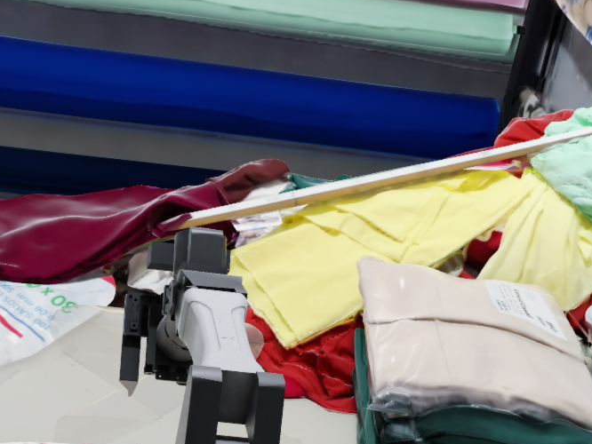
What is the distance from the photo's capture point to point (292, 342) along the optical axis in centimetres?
282.1

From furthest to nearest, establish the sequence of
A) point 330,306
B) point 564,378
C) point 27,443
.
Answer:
point 330,306 → point 564,378 → point 27,443

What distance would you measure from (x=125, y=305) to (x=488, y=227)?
0.772m

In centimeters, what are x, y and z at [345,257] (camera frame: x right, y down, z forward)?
(7.1, 5.2, 286.2)

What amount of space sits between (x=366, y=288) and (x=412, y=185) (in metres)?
0.258

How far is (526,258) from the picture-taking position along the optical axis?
9.347 feet

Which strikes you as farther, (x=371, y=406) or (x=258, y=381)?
(x=371, y=406)

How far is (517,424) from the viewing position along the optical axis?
258.0 centimetres

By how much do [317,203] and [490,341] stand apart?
15.96 inches

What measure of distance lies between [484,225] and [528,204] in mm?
73

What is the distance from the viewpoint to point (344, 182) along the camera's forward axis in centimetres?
291.1

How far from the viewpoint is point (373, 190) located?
2.914 metres

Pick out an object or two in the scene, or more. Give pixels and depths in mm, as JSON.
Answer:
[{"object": "bagged beige folded sheet", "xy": [424, 326], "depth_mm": 2636}, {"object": "dark green folded fabric", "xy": [508, 437], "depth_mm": 2583}, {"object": "long wooden stick", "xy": [281, 199], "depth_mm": 2913}]

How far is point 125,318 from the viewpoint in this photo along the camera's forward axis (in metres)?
2.236

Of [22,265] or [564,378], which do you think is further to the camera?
[22,265]

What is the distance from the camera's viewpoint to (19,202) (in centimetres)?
313.8

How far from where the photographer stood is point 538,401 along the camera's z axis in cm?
259.0

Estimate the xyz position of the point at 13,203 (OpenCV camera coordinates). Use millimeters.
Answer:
(-444, -29, 3135)
